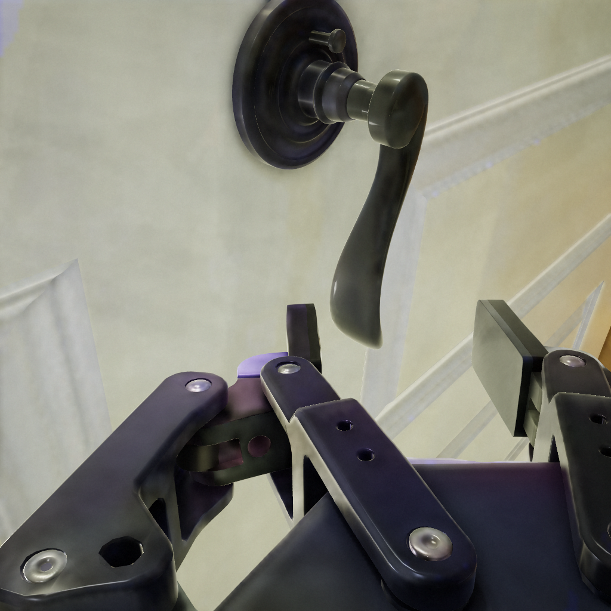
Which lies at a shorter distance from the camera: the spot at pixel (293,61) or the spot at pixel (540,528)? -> spot at pixel (540,528)
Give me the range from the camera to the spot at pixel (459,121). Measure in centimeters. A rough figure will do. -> 36
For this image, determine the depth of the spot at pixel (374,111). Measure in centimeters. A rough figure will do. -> 20
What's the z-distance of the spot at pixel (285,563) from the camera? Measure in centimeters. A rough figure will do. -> 8
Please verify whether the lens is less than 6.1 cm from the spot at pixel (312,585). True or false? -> False
